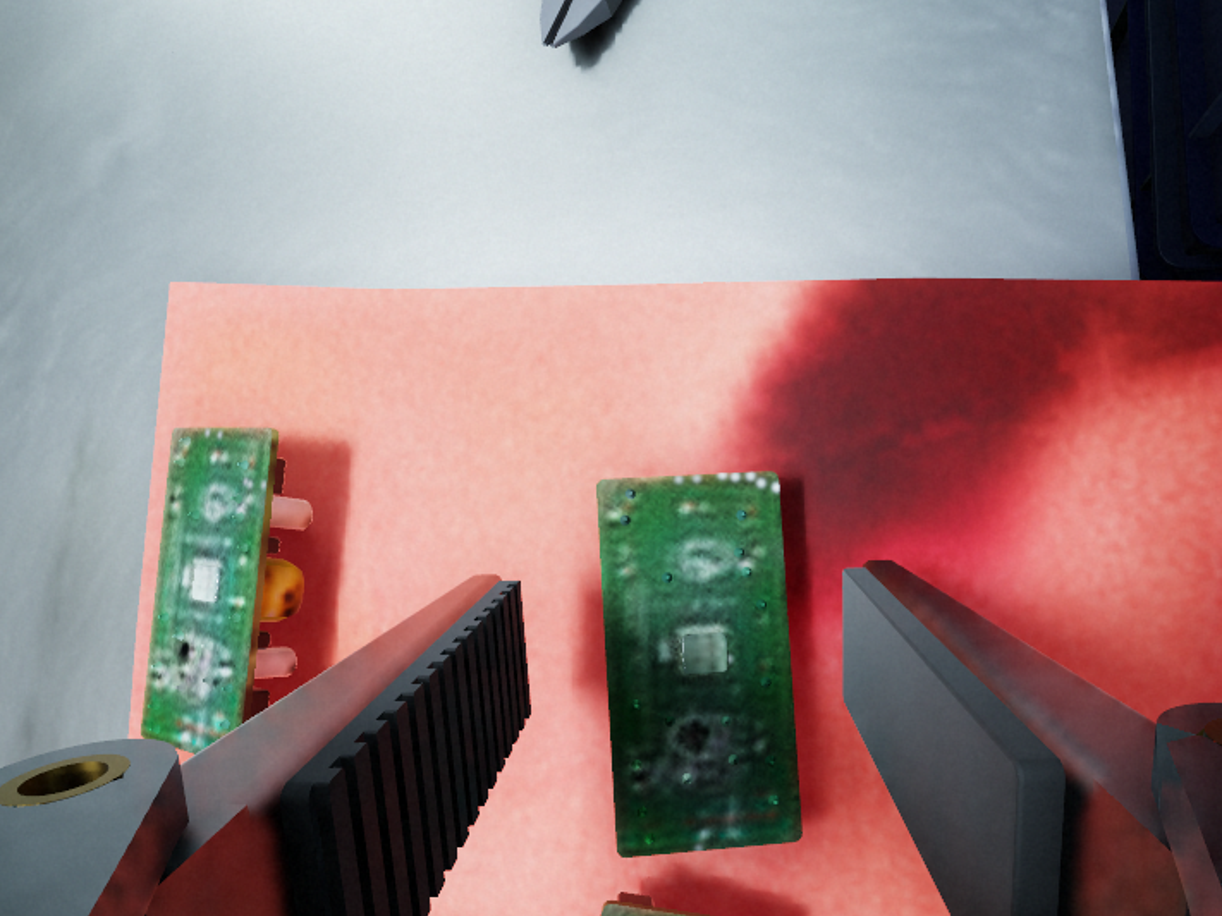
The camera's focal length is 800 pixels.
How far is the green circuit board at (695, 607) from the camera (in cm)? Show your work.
Physical size ≈ 5.7 cm
Edges: (688, 474), (709, 850)
Size in the image = sqrt((709 - 688)^2 + (850 - 474)^2) = 377 px
Depth = focal length * physical size / size in the image = 800 * 5.7 / 377 = 12.1 cm
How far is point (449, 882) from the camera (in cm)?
14.3
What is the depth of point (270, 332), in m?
0.154
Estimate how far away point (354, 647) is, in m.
0.148
